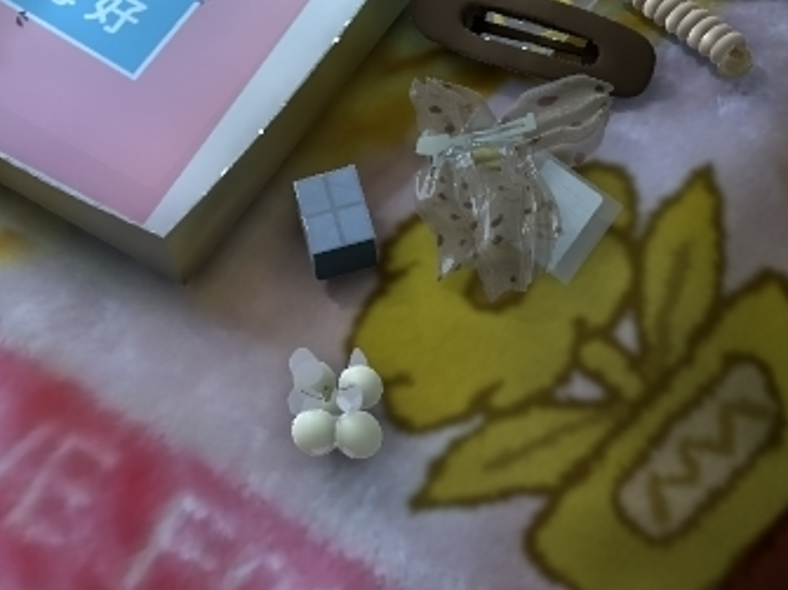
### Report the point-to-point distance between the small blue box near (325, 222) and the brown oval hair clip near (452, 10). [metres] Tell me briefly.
Somewhere around 0.13 metres.

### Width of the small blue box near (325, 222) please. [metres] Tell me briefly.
Best guess: 0.03 metres.

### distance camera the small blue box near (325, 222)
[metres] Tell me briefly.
Depth: 1.35 metres.

